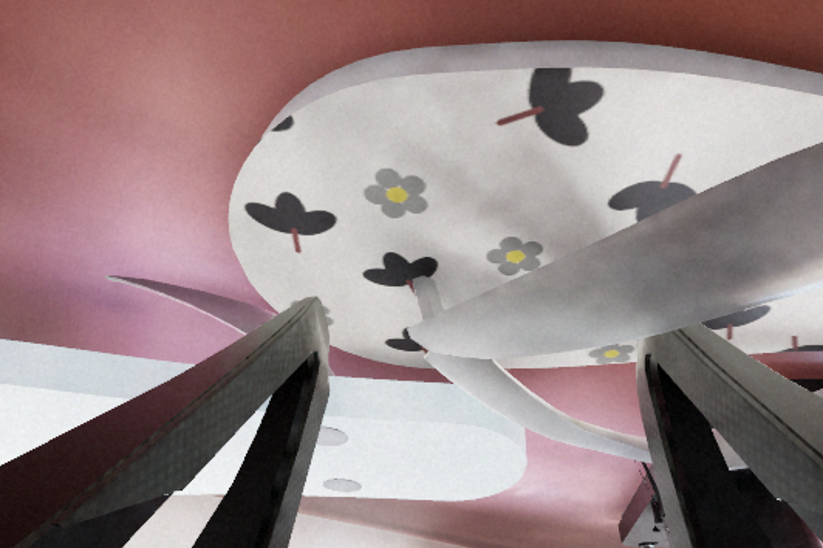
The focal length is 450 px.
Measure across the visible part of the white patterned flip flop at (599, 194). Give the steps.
Actual size ≈ 8.3 cm
Endpoints: (599, 42), (599, 451)
Apparent size = 451 − 42 = 409 px
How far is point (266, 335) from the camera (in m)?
0.08
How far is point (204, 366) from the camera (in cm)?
7.0
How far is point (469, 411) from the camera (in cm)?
12.6
